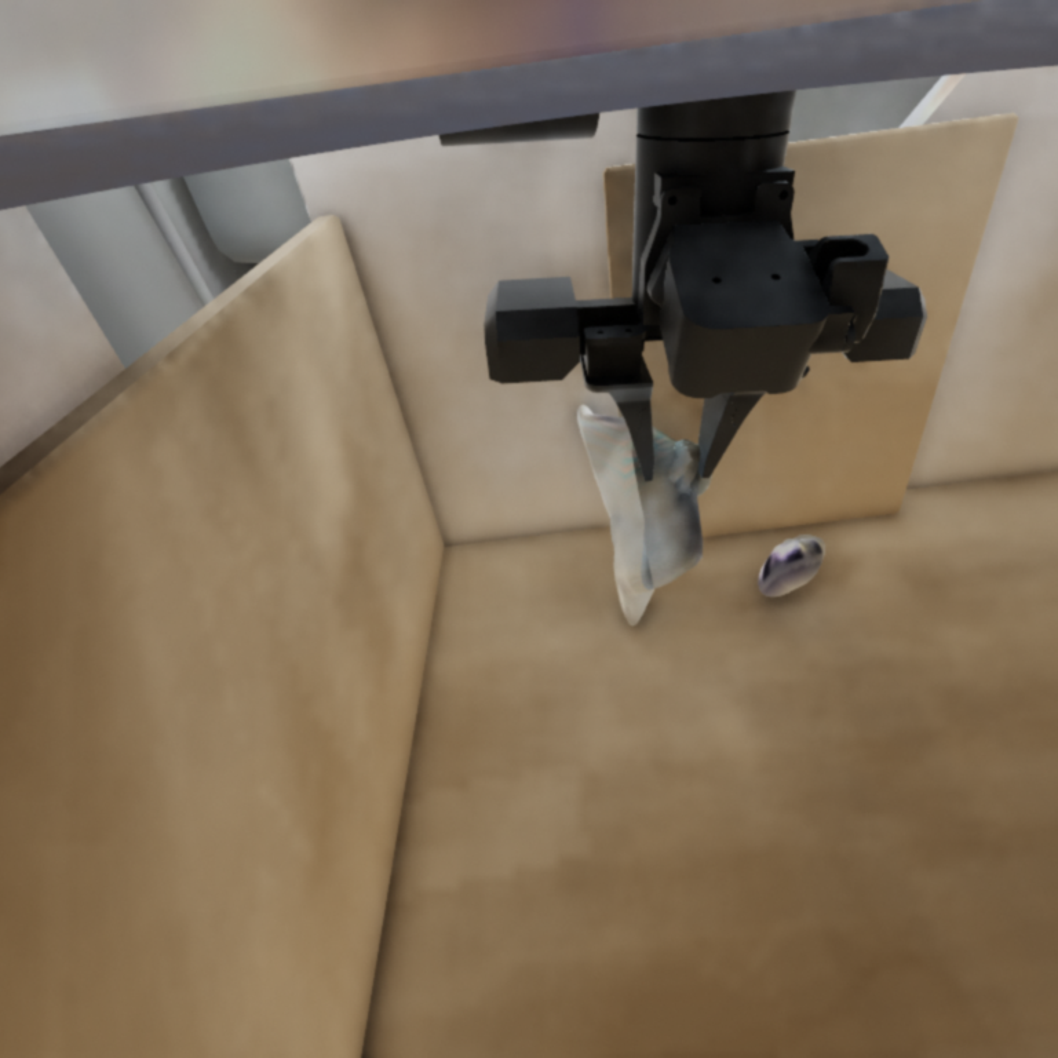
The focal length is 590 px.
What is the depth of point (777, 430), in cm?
37.1
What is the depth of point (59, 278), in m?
0.15
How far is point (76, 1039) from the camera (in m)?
0.11
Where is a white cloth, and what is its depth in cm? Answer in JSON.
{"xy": [655, 544], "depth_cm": 30.7}
